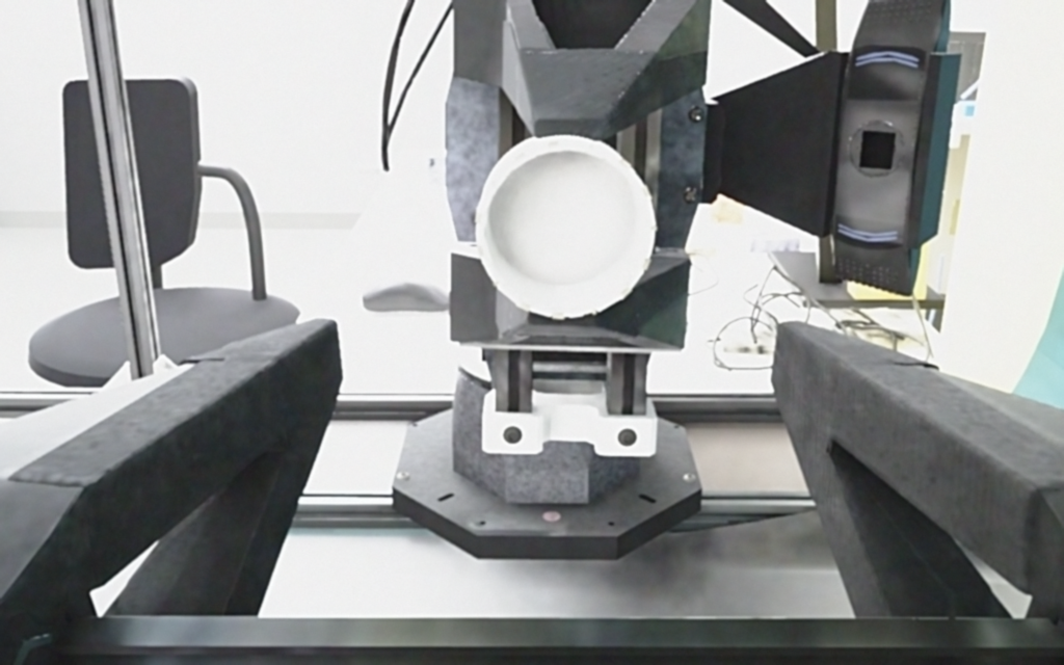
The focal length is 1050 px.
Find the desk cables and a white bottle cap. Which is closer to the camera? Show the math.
Desk cables: pixel (724, 367), depth ≈ 97.3 cm
White bottle cap: pixel (532, 246), depth ≈ 19.4 cm
Comparison: 19.4 < 97.3
Closer: white bottle cap
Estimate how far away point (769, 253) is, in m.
1.334
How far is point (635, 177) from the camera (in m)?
0.175
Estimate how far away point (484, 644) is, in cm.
8.8
